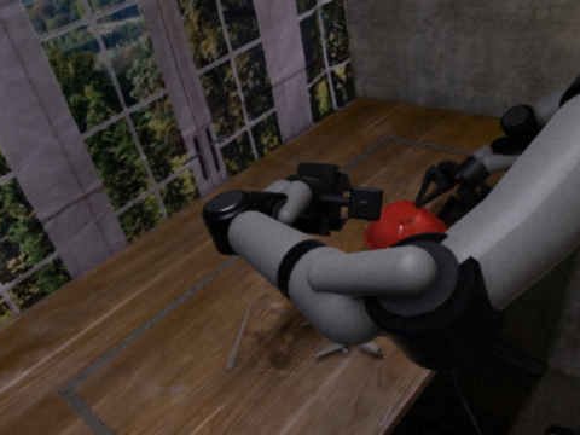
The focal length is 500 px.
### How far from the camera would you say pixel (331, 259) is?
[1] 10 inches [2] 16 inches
[2] 16 inches

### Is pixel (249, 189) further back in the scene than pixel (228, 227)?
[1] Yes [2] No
[1] Yes

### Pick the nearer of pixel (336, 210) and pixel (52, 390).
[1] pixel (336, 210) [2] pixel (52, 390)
[1] pixel (336, 210)

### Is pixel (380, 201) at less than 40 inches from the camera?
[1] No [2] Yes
[2] Yes

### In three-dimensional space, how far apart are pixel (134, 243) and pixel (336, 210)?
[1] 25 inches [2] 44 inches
[1] 25 inches

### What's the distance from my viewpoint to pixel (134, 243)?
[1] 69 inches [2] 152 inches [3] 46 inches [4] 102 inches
[3] 46 inches

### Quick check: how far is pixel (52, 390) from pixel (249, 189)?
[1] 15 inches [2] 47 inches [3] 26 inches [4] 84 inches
[3] 26 inches

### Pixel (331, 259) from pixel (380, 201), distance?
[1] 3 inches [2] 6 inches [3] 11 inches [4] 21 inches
[3] 11 inches

